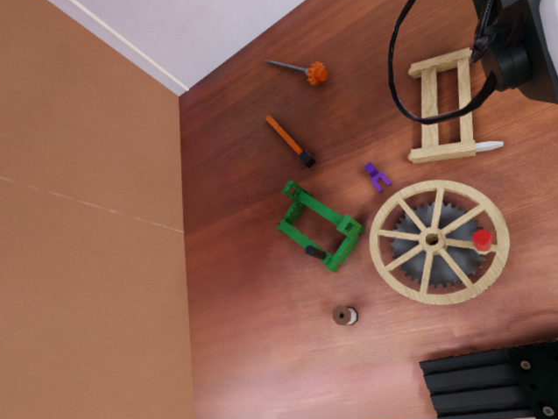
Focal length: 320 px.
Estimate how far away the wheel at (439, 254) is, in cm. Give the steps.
Physical size ~ 15.1 cm
Edges: (439, 179), (439, 304)
Apparent size = 304 - 179 = 125 px
Distance from the camera = focal length * physical size / apparent size = 320 * 15.1 / 125 = 38.7 cm
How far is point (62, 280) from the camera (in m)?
0.45
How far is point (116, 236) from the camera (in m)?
0.55
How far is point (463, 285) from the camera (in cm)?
38.9
